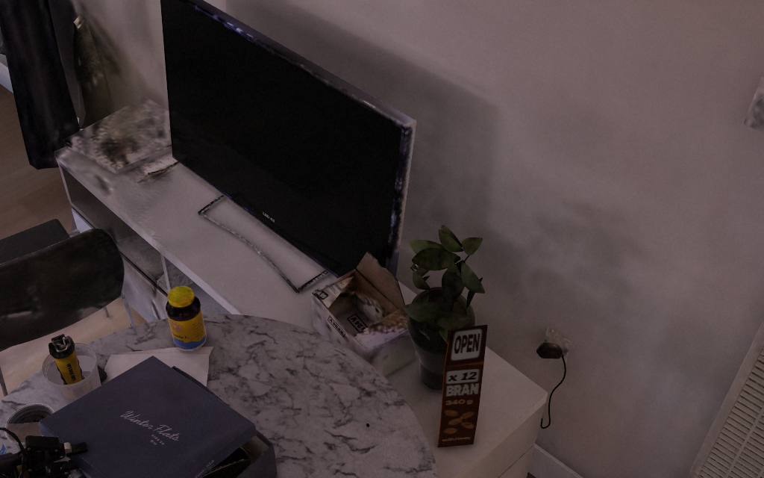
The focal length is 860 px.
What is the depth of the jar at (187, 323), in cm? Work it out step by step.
Actual size ≈ 7.9 cm
Edges: (170, 328), (203, 320)
Size in pixels = √((203 - 170)² + (328 - 320)²) = 34 px
Depth = focal length · actual size / size in pixels = 860 · 7.9 / 34 = 199.8 cm
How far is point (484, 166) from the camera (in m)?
2.16
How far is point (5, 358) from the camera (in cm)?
297.4
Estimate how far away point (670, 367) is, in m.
2.07
